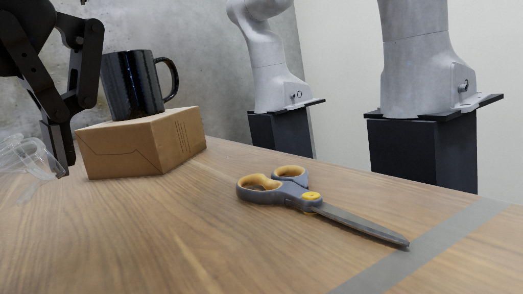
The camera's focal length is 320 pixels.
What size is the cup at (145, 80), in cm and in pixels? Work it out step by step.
Actual size ≈ 13.6 cm
Edge pixels: (103, 89), (178, 74)
Size in the image = √((178 − 103)² + (89 − 74)²) = 76 px
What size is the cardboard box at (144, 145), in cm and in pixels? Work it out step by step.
Actual size ≈ 20.9 cm
Edge pixels: (82, 158), (204, 134)
Size in the image = √((204 − 82)² + (158 − 134)²) = 124 px
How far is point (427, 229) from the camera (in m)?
0.23
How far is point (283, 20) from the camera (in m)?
1.60
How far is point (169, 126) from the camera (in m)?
0.51
